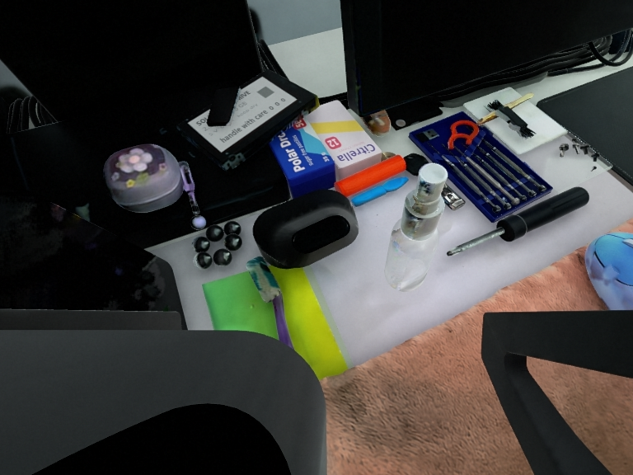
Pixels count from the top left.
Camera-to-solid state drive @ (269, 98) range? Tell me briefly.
Maybe 0.304 m.
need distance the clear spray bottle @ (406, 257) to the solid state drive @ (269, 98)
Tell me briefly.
I get 0.195 m.
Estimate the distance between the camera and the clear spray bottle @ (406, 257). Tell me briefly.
0.200 m from the camera.
